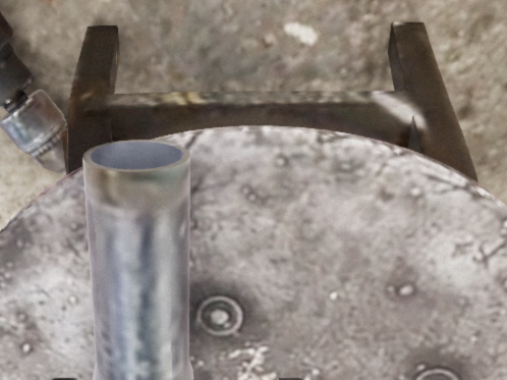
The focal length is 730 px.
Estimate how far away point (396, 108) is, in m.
0.336
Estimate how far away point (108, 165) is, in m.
0.213
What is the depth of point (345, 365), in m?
0.246
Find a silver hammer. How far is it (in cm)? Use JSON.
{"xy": [126, 177], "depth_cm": 18.9}
